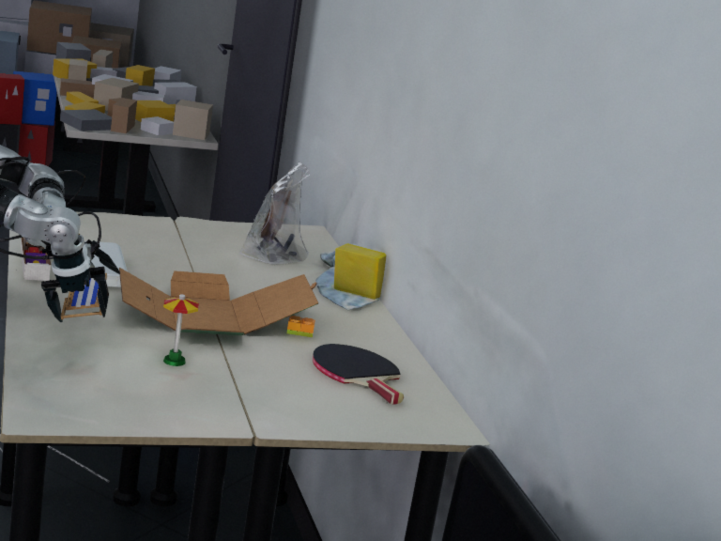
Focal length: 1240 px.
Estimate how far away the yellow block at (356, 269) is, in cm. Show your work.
True size ~ 11.3 cm
Edges: (335, 264), (383, 277)
Size in pixels = sqrt((383 - 335)**2 + (277 - 264)**2) = 50 px
Distance from the camera = focal length * true size / size in pixels = 1240 * 11.3 / 50 = 280.2 cm
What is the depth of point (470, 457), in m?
2.00
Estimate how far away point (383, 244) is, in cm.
283.5
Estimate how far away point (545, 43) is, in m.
2.08
